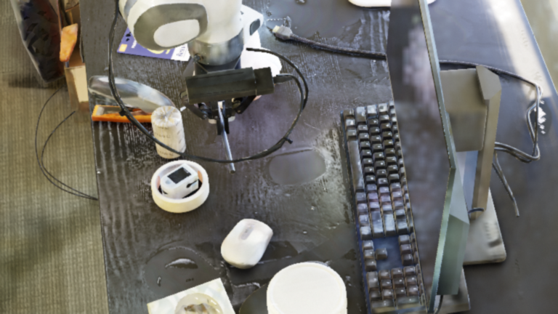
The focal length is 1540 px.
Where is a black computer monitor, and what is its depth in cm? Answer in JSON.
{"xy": [445, 153], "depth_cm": 202.2}
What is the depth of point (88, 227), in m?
3.445
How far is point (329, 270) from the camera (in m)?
2.121
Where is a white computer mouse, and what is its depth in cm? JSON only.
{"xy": [249, 237], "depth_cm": 240.2}
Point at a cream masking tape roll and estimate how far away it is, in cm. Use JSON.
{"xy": [191, 205], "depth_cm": 248.4}
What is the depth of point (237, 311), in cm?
234.6
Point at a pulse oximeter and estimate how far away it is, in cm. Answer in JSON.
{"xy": [187, 180], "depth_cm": 249.2}
